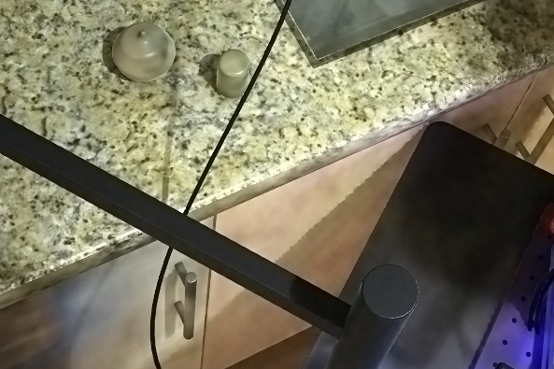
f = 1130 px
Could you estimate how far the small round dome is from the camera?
The distance from the camera to the small round dome comes out to 1027mm.
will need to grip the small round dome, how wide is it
The small round dome is approximately 55mm in width.
